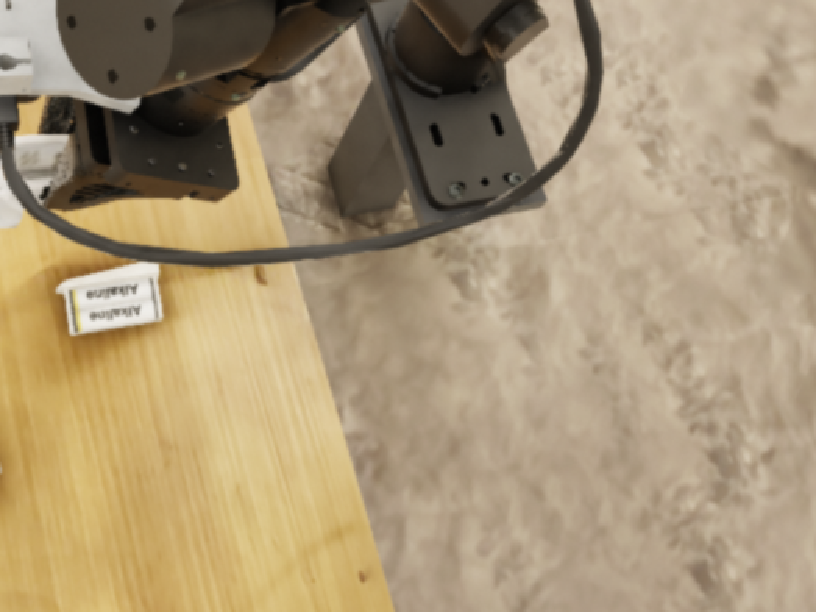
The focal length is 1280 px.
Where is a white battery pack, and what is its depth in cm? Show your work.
Location: (141, 303)
Edge pixels: (65, 305), (158, 290)
Apparent span = √((158 − 65)² + (305 − 290)²) = 94 px
True span ≈ 5.0 cm
Distance = focal length × true span ÷ apparent span = 1280 × 5.0 ÷ 94 = 68.1 cm
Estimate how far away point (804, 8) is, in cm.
114.8
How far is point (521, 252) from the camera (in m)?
0.986
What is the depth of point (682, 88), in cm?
108.4
